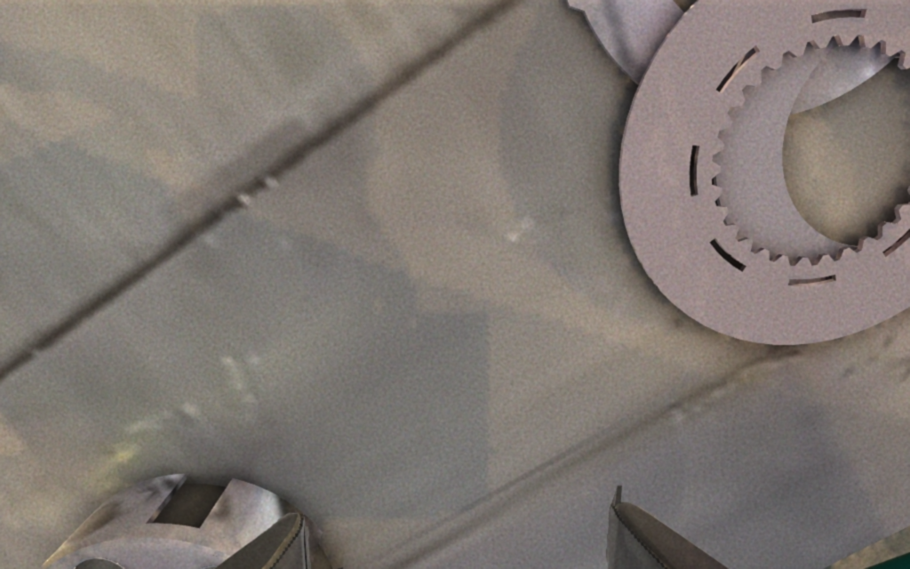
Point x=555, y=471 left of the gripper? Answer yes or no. No
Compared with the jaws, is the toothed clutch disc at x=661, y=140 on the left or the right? Right, as far as I can tell.
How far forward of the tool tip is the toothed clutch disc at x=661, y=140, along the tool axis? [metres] It's 0.073 m.
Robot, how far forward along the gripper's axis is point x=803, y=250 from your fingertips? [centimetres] 7.6 cm forward.
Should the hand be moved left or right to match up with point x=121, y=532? Pretty sure it's left.
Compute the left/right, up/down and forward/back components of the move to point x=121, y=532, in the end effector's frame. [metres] You'd move 0.095 m left, 0.044 m down and 0.051 m forward.
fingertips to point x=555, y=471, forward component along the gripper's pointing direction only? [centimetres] 7.8 cm along the approach axis.
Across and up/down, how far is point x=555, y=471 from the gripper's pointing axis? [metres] The alignment correction needed for point x=555, y=471 in the gripper frame is 0.033 m right and 0.043 m down.
